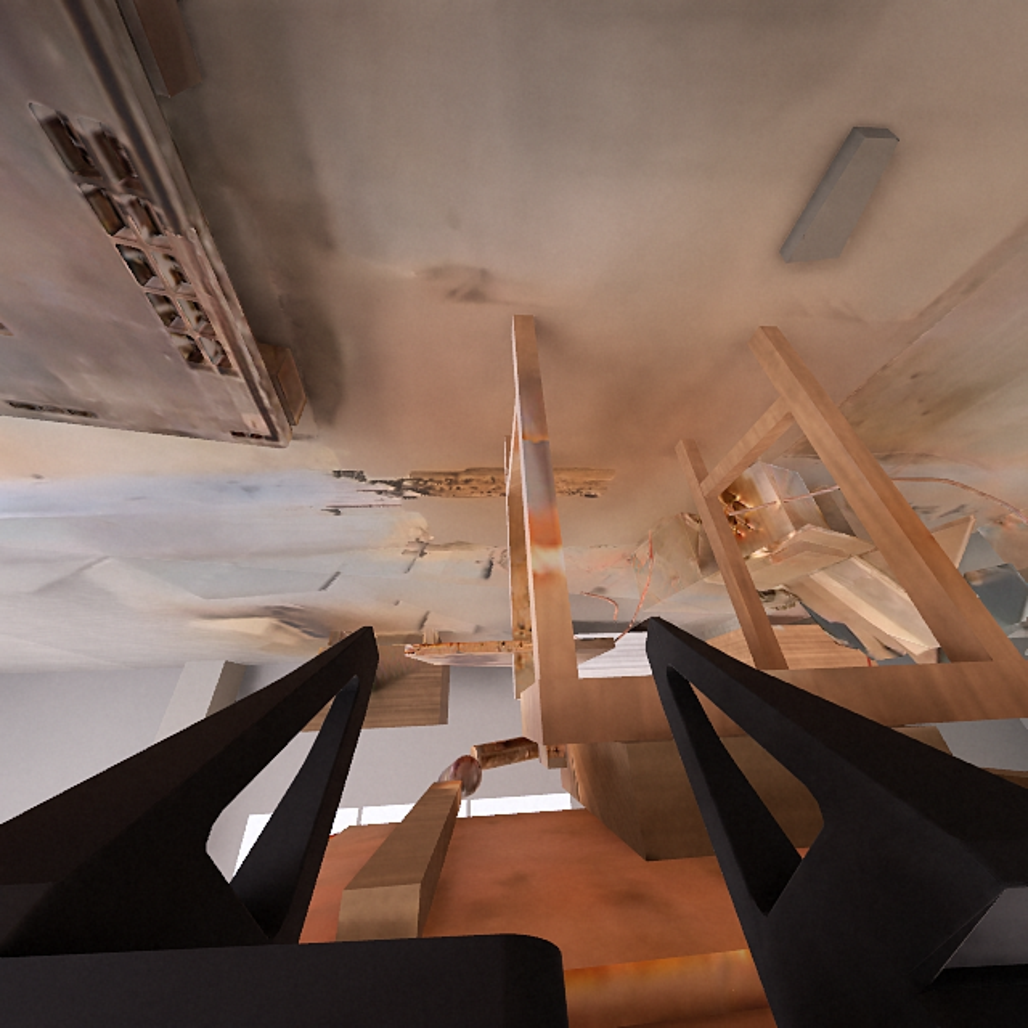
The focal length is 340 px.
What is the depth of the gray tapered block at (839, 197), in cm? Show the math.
Real size ≈ 8.1 cm
Edge pixels: (818, 184), (862, 211)
Size in pixels = √((862 - 818)² + (211 - 184)²) = 52 px
Distance from the camera = focal length × real size / size in pixels = 340 × 8.1 / 52 = 53.0 cm
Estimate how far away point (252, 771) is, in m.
0.06
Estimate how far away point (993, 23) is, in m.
0.41
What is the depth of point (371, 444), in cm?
97.9
